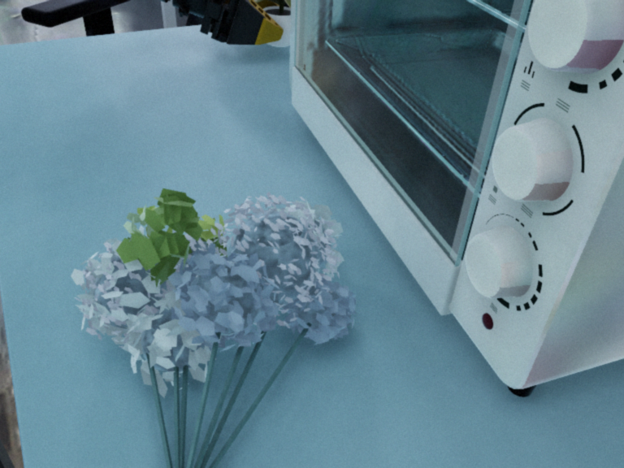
[request] Of the point at (335, 327) and the point at (344, 162), which lies nearer to the camera?
[reply] point at (335, 327)
[request] From where the camera is, is the point at (248, 224) the more distant one compared to the point at (605, 39)?
[reply] Yes
[request] Tell me how far into the scene the point at (124, 269) sits, measured from the camera. I need it in centimetres.
[reply] 32.0
[request] What distance is the point at (574, 285) from the camera at (centimetres)?
[reply] 26.2
[request] Give the depth of the point at (552, 196) relative to the camera. I need it in centimetres.
[reply] 25.3
[request] What's the straight distance from the point at (335, 327) over to the point at (605, 39) (centimetres)?
[reply] 21.2
